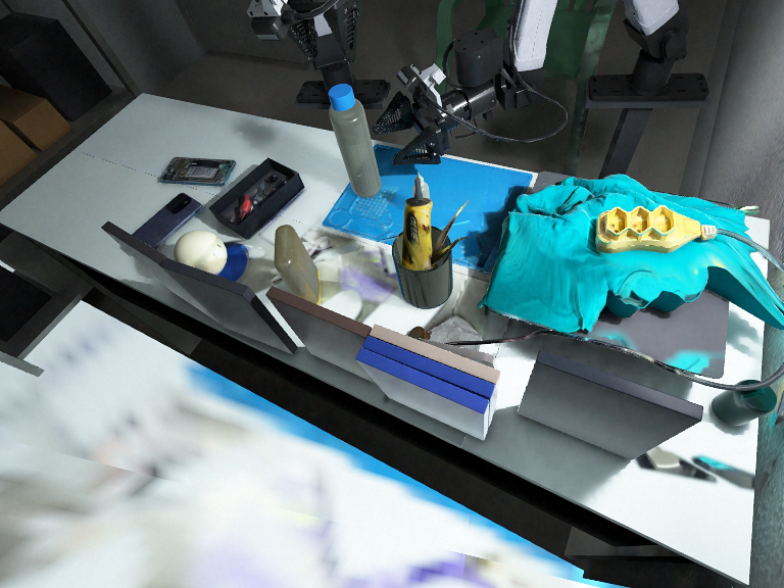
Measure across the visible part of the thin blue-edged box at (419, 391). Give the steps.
Actual size ≈ 13.6 cm
Opposite edges: (362, 367), (487, 421)
Size in pixels = √((487 - 362)² + (421 - 367)²) = 136 px
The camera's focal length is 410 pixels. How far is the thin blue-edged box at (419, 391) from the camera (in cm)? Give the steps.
Distance = focal length · actual size / size in pixels = 410 · 13.6 / 136 = 41.0 cm
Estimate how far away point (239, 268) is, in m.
0.72
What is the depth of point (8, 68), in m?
1.39
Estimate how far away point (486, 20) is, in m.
1.69
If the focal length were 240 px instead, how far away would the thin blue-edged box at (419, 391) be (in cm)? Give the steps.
Distance = focal length · actual size / size in pixels = 240 · 13.6 / 136 = 24.0 cm
